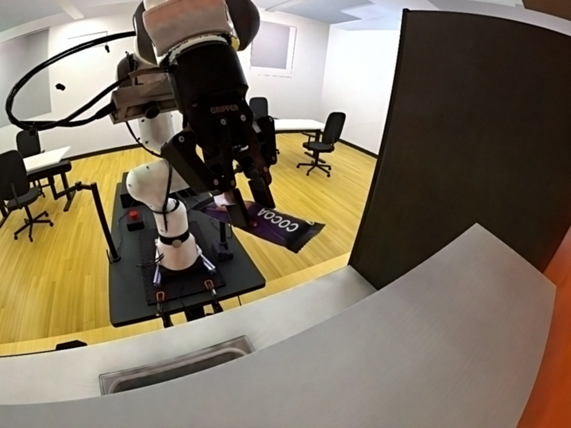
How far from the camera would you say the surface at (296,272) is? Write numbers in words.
two thousand one hundred eighty-two millimetres

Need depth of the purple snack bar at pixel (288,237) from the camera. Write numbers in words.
two hundred twenty-one millimetres

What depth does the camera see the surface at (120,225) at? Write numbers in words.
one thousand one hundred millimetres

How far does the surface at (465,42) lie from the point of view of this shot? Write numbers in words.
four hundred twenty-six millimetres

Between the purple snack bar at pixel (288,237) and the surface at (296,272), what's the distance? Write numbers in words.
two thousand twenty-four millimetres

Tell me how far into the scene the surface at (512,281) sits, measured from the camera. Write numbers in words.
two hundred forty millimetres

